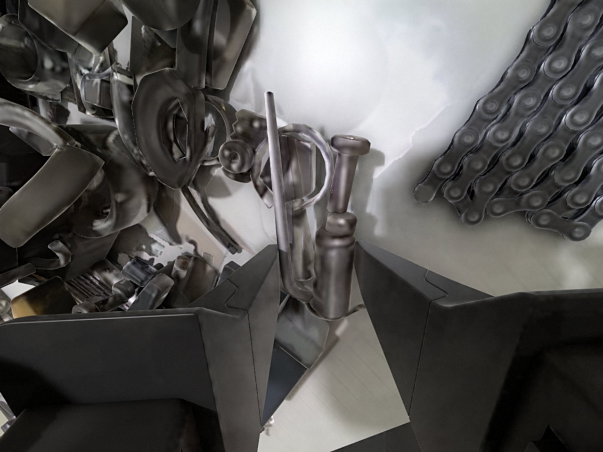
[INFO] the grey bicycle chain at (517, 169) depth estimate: 0.108 metres
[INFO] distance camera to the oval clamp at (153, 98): 0.124 metres
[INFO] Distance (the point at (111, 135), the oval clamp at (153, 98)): 0.034 metres
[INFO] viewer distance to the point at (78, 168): 0.118 metres
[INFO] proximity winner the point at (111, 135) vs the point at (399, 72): the point at (399, 72)
